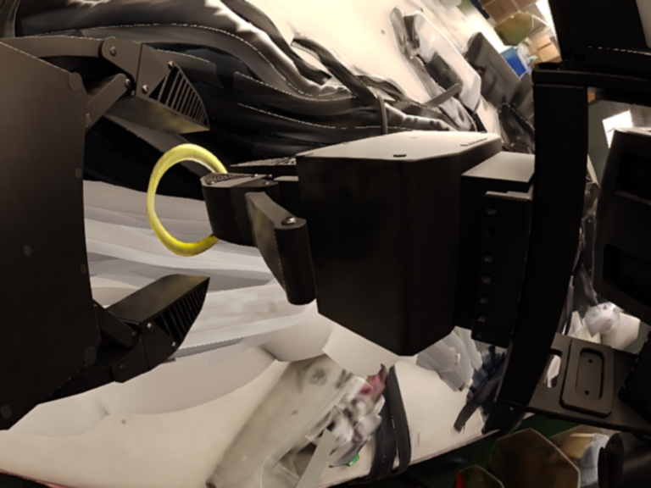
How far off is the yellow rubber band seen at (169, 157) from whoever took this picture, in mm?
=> 157 mm
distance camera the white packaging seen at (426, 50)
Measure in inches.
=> 26.6 in
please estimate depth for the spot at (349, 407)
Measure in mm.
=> 275 mm
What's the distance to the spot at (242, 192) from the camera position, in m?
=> 0.128 m
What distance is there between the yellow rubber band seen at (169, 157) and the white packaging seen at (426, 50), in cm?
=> 75.9 cm
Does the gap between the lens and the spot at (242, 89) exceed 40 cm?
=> no
